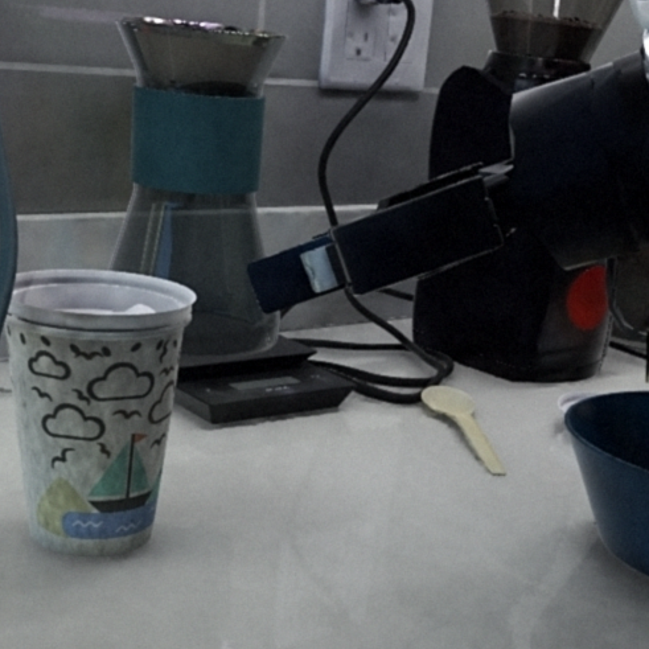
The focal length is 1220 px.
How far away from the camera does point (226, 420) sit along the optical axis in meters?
0.792

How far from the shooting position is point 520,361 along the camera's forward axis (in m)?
0.945

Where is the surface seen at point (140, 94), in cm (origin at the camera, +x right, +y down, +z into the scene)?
(-12.0, -15.0, 82.8)

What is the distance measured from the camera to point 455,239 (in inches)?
17.62

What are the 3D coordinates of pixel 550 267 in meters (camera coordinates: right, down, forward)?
(0.171, -0.043, 0.928)

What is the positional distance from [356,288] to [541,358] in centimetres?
51.8

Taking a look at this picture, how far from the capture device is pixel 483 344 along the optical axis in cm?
96.5

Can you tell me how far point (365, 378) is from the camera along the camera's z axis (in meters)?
0.913

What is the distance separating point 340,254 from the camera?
0.461 meters

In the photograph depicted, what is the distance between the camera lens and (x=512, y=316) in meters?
0.942

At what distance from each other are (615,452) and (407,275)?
29.1cm

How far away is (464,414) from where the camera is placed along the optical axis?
0.834m

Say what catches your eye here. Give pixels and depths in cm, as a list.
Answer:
- patterned paper cup (103, 402): 55.4 cm
- black coffee scale (268, 385): 82.4 cm
- black power cord (405, 382): 90.6 cm

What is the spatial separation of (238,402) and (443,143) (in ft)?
1.027
